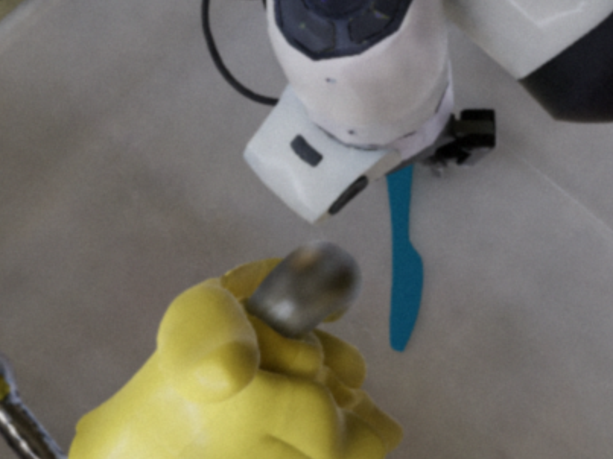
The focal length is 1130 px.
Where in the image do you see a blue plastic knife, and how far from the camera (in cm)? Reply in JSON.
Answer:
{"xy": [406, 268], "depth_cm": 83.7}

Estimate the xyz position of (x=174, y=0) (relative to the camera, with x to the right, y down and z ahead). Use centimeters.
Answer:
(-10.3, -17.9, 87.1)

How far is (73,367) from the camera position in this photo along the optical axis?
2.789 ft

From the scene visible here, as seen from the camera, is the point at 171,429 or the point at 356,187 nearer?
the point at 171,429

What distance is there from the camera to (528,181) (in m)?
0.850

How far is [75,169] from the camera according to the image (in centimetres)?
89.6

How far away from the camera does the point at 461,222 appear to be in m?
0.847

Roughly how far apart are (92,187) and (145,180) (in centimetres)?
4.3

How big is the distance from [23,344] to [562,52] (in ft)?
1.646

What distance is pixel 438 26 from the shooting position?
54.4 centimetres

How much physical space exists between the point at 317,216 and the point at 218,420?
237 millimetres

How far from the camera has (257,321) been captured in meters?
0.439

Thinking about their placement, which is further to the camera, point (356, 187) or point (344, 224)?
point (344, 224)

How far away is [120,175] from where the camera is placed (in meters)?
0.900

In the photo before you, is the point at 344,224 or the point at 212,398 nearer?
the point at 212,398

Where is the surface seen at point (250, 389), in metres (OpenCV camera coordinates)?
(-0.021, 0.059, 0.421)

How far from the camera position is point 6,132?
0.834m

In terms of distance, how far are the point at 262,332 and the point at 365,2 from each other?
0.541ft
